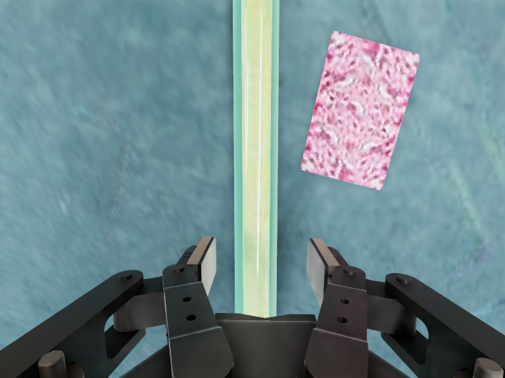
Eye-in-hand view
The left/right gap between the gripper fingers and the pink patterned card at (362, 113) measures 6.5 centimetres right.
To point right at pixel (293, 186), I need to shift 2.2 centimetres right and 3.3 centimetres up.
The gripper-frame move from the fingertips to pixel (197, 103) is 4.1 centimetres left, 8.7 centimetres up and 3.9 centimetres forward.
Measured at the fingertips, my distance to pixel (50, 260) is 15.7 centimetres.
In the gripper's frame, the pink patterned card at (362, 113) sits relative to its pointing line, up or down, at 8.1 centimetres up.
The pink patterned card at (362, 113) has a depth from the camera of 17.2 centimetres.
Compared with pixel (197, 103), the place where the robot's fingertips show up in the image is lower.
